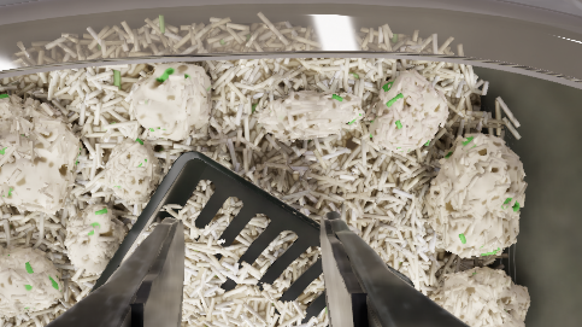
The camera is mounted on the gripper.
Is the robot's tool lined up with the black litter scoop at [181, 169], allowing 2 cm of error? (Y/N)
N
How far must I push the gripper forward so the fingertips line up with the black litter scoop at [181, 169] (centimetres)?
3.8 cm from the fingertips.
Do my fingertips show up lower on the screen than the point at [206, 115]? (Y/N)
Y.
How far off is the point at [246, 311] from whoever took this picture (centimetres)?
22.7 cm from the camera.
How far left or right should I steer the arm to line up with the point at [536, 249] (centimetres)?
11.3 cm to the right, approximately.
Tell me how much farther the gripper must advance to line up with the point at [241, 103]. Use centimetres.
Around 6.7 cm forward.
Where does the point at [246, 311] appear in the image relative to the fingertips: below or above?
The point at [246, 311] appears below the fingertips in the image.
